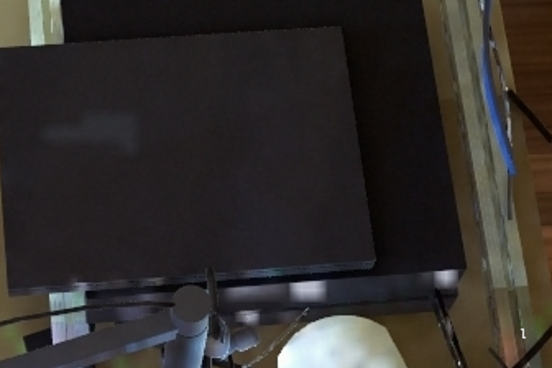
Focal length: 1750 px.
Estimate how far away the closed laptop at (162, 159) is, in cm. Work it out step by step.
Actual size: about 35.8 cm
Opposite edges: (0, 172), (357, 145)
Apparent size = sqrt((357 - 0)^2 + (172 - 145)^2) = 358 px
Depth = focal length * actual size / apparent size = 1750 * 35.8 / 358 = 175.0 cm
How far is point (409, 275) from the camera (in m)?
1.75
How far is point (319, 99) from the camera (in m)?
1.78
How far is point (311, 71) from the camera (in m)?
1.79
